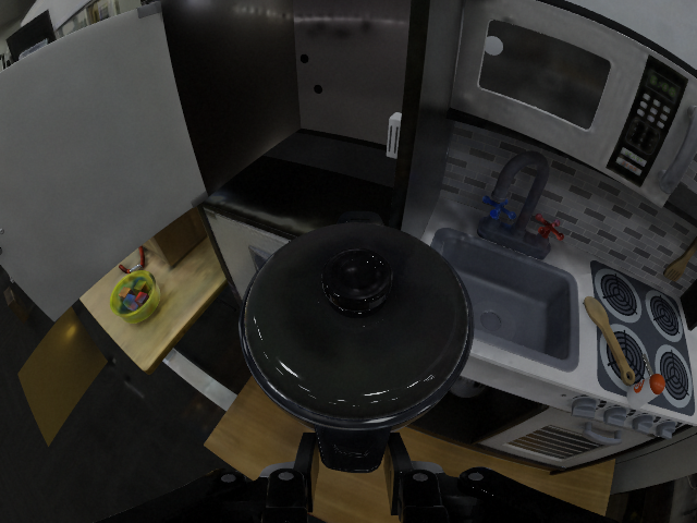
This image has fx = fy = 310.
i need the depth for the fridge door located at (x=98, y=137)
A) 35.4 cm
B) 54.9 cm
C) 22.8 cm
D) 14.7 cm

C)

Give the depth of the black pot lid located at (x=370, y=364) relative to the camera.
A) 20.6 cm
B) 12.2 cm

B)

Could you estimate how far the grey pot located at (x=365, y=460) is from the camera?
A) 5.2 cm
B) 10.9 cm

B)

